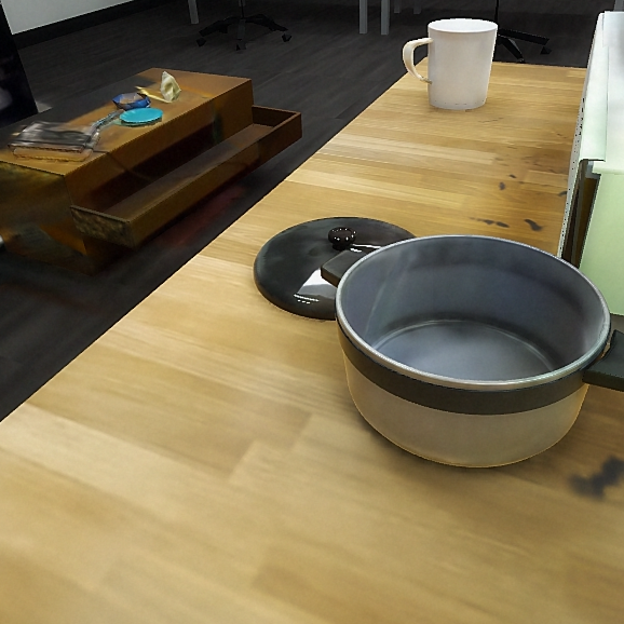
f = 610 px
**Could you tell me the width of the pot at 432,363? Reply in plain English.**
The width across the pot at 432,363 works out to 11.7 cm.

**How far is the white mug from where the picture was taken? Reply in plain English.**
The white mug has a depth from the camera of 64.3 cm.

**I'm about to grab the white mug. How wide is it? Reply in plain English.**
The white mug has a width of 9.7 cm.

